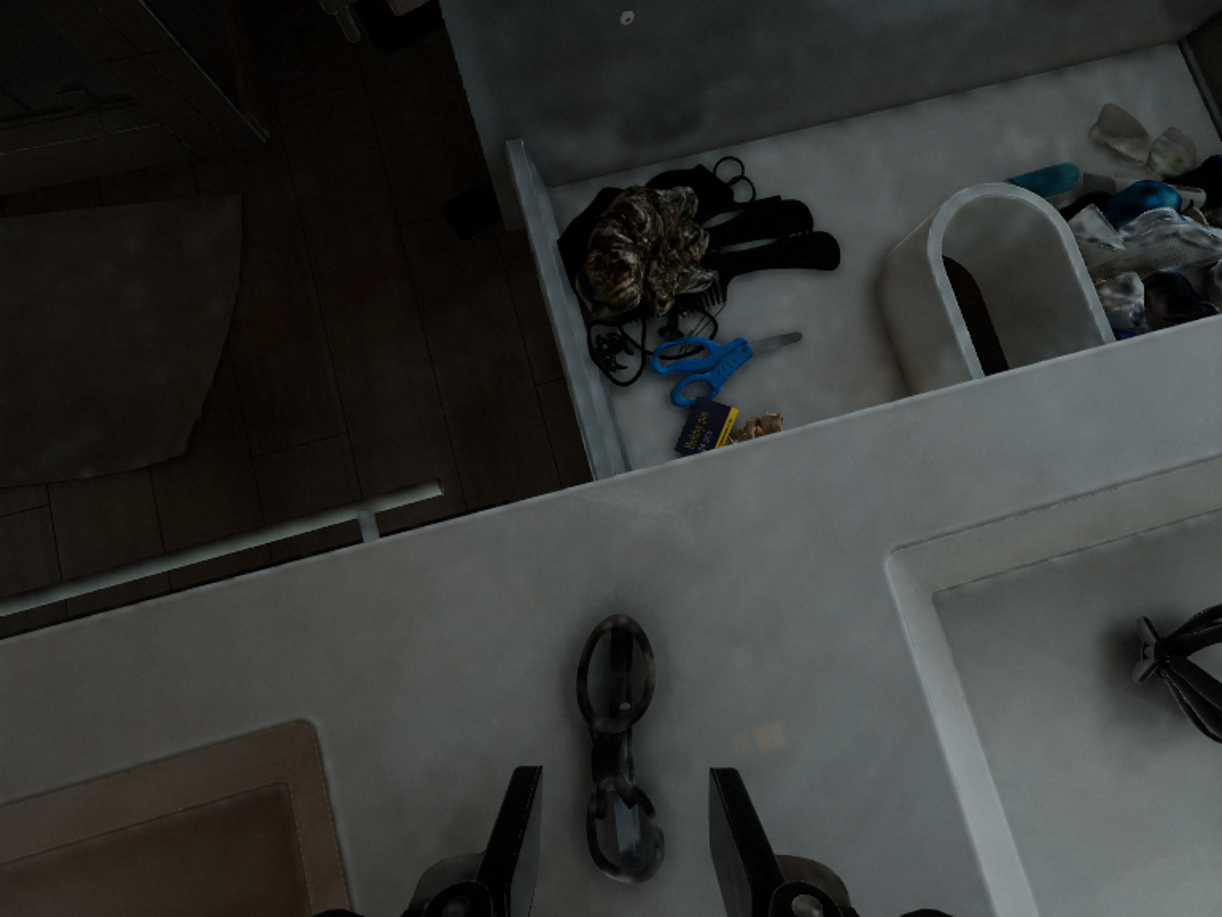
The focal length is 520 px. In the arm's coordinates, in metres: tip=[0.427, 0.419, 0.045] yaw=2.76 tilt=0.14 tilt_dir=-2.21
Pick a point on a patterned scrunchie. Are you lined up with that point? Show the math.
Patterned scrunchie: pixel (638, 234)
Where the gripper would land: (620, 754)
Gap right in the picture ≈ 0.027 m
Gap up in the picture ≈ 0.291 m
Picture right, in the arm's axes = (cos(yaw), sin(yaw)) = (cos(2.76), sin(2.76)) = (-0.928, 0.372)
Picture up, in the arm's axes = (-sin(yaw), cos(yaw)) = (-0.372, -0.928)
Move = gap right * picture right + gap up * picture up = 0.027 * (-0.928, 0.372) + 0.291 * (-0.372, -0.928) = (-0.133, -0.260) m
Goal = tip + move = (0.427, 0.419) + (-0.133, -0.260) = (0.294, 0.159) m
Length of the move = sqrt((-0.133)^2 + (-0.260)^2) = 0.292 m
Lined up (within 0.02 m)? 0.292 >= 0.02, so no
